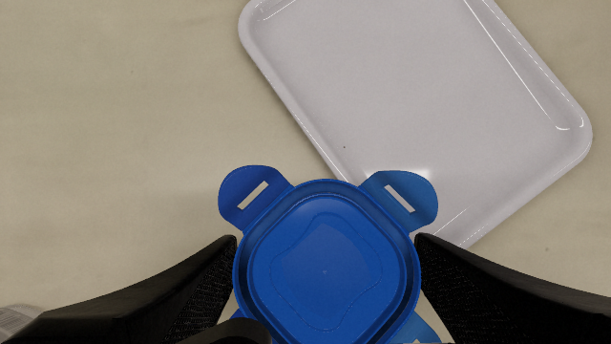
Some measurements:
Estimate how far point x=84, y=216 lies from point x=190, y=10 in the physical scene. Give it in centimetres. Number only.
19.1

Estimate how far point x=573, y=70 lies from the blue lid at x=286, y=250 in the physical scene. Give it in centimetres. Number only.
28.6

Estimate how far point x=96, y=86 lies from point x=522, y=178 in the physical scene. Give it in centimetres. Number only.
35.6

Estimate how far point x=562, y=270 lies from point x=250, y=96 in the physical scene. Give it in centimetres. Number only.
28.8

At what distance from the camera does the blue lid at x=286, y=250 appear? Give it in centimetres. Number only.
11.3

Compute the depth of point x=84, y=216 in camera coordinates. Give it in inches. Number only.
7.2

